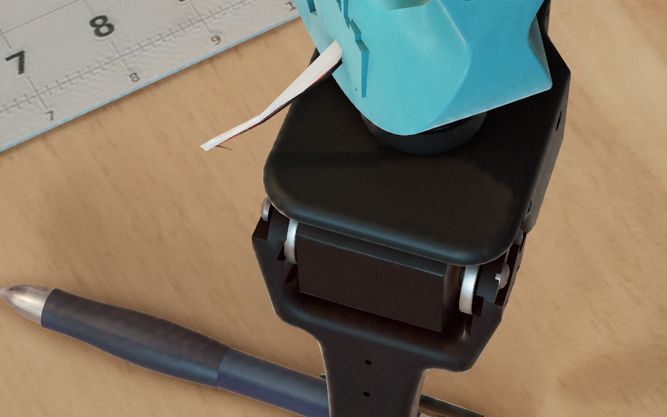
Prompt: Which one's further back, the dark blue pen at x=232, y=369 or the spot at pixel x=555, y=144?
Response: dark blue pen at x=232, y=369

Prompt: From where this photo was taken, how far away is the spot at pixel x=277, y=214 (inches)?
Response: 13.6

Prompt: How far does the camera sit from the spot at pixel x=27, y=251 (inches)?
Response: 19.3

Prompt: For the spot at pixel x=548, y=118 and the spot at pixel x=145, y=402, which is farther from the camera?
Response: spot at pixel x=145, y=402

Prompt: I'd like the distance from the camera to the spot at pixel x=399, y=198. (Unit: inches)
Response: 13.2

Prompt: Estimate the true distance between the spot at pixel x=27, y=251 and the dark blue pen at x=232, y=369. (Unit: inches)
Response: 2.8

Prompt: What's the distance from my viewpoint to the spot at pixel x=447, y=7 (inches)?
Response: 11.1

